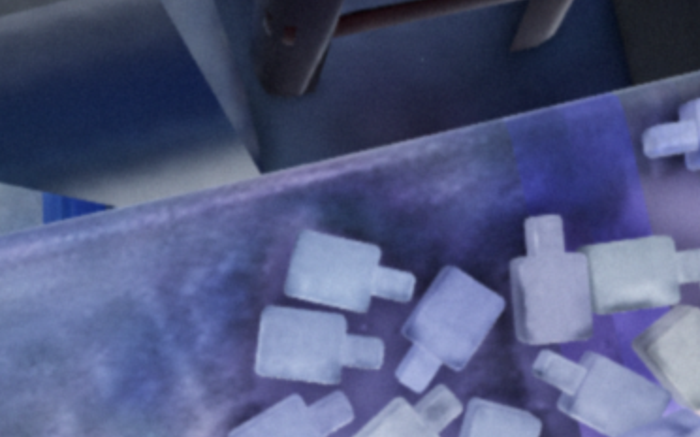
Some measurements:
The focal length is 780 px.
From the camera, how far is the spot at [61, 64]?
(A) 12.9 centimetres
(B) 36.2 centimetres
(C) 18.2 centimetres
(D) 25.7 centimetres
(D) 25.7 centimetres

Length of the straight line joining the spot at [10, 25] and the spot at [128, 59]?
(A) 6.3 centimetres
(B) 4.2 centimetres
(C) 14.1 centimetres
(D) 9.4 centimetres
(A) 6.3 centimetres

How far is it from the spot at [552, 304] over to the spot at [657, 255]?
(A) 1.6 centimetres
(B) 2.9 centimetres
(B) 2.9 centimetres

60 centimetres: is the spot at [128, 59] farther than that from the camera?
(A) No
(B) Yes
(A) No

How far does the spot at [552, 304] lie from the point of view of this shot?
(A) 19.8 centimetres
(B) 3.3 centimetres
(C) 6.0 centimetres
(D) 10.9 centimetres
(A) 19.8 centimetres

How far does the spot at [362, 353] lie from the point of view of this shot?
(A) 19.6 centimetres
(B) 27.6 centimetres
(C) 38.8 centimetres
(A) 19.6 centimetres

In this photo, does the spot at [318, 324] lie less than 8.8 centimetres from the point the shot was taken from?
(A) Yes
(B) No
(B) No

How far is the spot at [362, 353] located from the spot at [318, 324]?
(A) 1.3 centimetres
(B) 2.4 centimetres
(A) 1.3 centimetres

